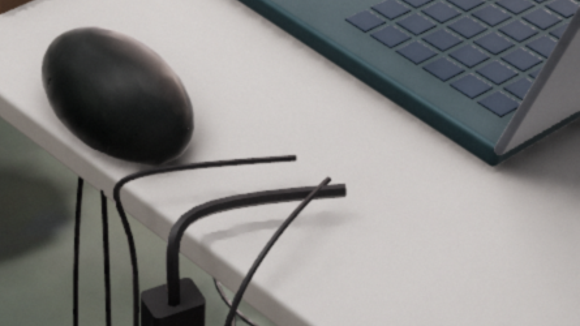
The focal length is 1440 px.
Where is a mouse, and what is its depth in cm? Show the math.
Location: (115, 94)
Opposite edges: (92, 148), (144, 43)
Span in the image = √((144 − 92)² + (148 − 43)²) = 117 px
True span ≈ 5.6 cm
Depth = focal length × true span / span in the image = 1440 × 5.6 / 117 = 68.9 cm
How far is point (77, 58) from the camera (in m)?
0.661
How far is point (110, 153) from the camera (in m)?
0.648
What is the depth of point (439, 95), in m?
0.677
